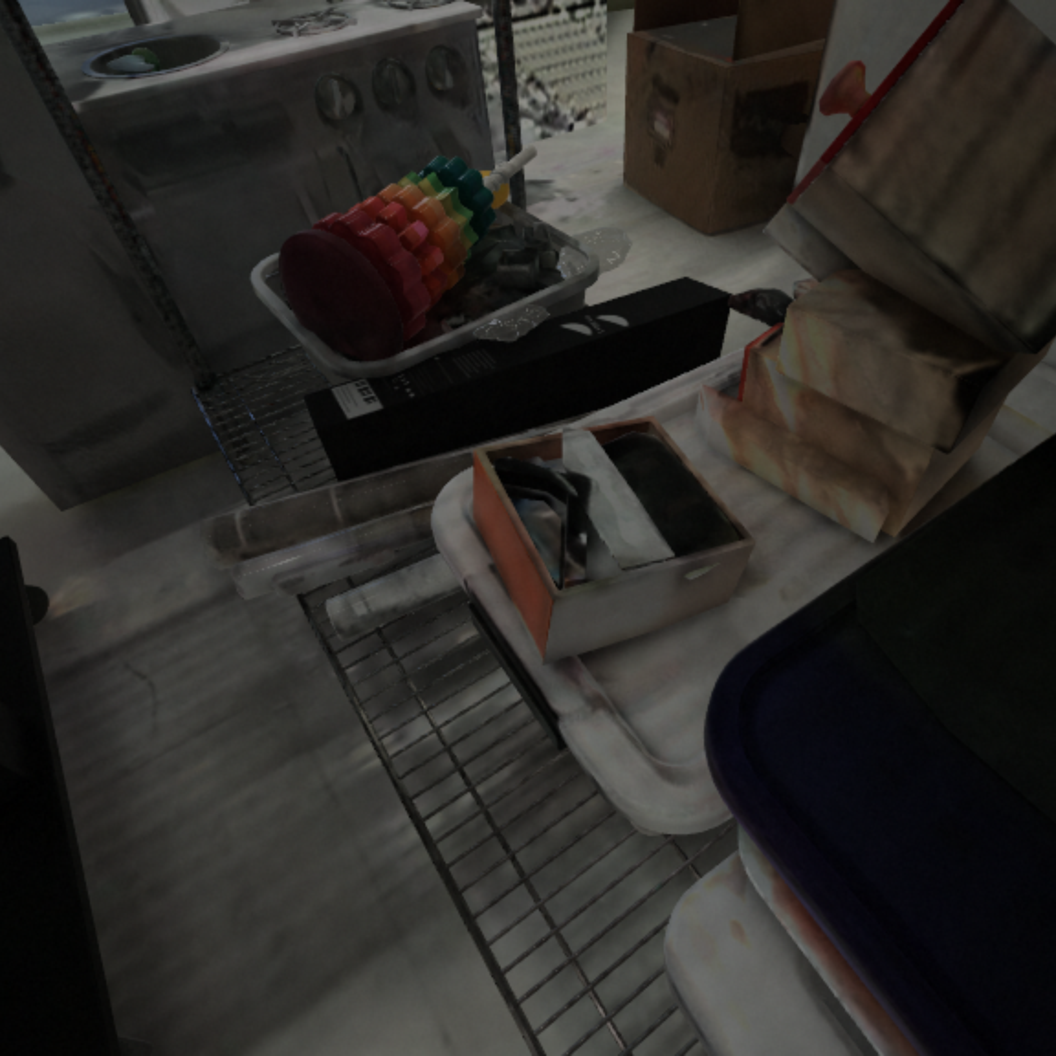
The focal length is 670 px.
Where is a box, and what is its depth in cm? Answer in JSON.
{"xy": [833, 382], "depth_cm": 41.4}
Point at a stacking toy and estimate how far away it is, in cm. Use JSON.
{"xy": [321, 299], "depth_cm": 66.9}
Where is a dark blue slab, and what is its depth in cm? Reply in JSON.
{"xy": [871, 798], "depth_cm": 27.9}
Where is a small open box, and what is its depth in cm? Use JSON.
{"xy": [556, 629], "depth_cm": 37.0}
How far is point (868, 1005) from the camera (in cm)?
27.6
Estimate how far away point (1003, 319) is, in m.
0.323
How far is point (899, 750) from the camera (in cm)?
29.0
